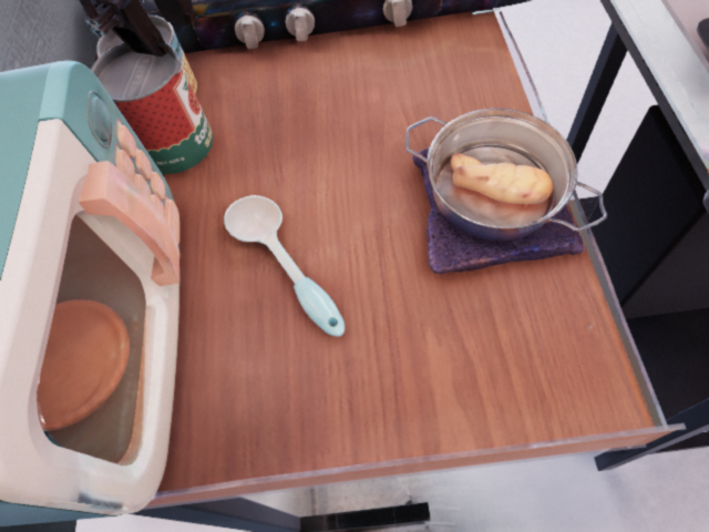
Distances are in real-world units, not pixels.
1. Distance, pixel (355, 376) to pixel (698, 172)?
~31.0 cm
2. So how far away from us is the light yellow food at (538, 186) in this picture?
~35.3 cm
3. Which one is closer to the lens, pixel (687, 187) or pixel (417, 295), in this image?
pixel (417, 295)
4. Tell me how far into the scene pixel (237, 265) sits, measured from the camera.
~38.1 cm
